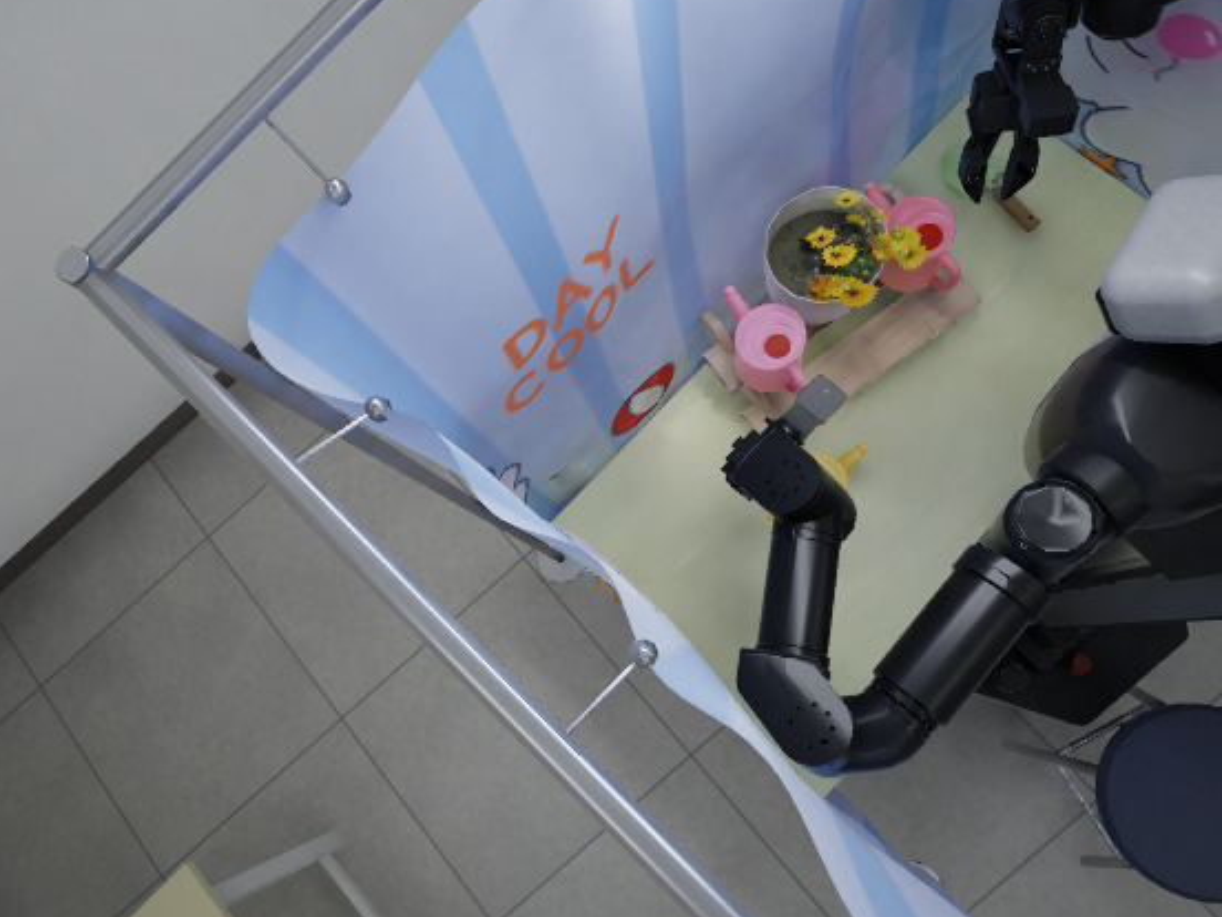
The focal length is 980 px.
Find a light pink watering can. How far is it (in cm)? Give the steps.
Position in the image: (769, 364)
Endpoints: (735, 345), (805, 334)
Apparent size = √((805 − 735)² + (345 − 334)²) = 71 px
Real size ≈ 9.7 cm
Depth = focal length × real size / apparent size = 980 × 9.7 / 71 = 133.9 cm
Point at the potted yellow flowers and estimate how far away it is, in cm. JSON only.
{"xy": [809, 229], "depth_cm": 142.0}
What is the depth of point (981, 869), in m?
2.085
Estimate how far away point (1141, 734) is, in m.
1.669
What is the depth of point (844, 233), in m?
1.407
